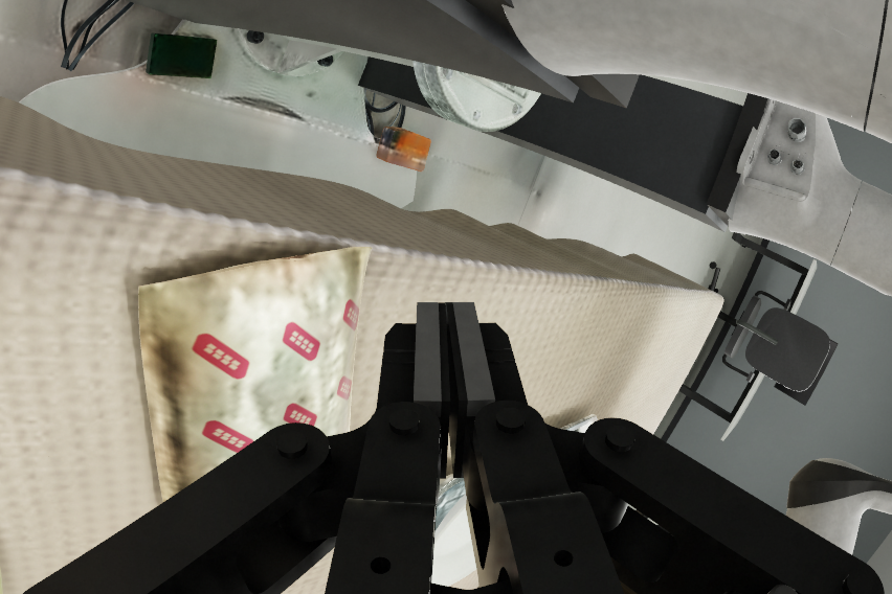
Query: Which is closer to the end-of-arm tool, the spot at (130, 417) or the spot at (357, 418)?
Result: the spot at (130, 417)
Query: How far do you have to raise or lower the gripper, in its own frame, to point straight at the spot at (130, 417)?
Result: 0.064 meters down
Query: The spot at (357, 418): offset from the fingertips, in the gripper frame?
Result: 0.039 meters left, 0.128 meters down, 0.108 meters forward
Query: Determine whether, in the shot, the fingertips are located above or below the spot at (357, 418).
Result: above
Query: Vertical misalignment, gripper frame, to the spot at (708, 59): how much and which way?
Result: 0.067 meters up
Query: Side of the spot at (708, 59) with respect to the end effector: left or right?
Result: right
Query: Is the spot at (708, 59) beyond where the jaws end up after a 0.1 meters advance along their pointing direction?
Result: no
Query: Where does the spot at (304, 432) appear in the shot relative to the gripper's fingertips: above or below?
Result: below
